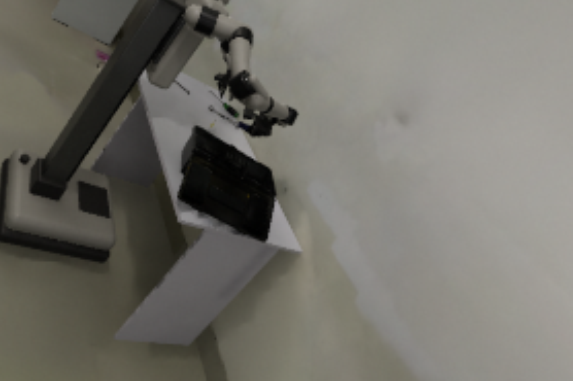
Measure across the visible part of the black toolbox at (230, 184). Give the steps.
Physical size ≈ 40.4 cm
Endpoints: (181, 160), (273, 206)
Size in pixels = √((273 − 181)² + (206 − 160)²) = 103 px
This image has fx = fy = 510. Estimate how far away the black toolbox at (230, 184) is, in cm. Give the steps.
Distance = focal length × physical size ÷ size in pixels = 510 × 40.4 ÷ 103 = 200.0 cm
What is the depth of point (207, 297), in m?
2.17
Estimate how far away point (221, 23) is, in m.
1.84
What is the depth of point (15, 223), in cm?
202.7
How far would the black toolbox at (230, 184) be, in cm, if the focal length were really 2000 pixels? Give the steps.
Distance = focal length × physical size ÷ size in pixels = 2000 × 40.4 ÷ 103 = 784.5 cm
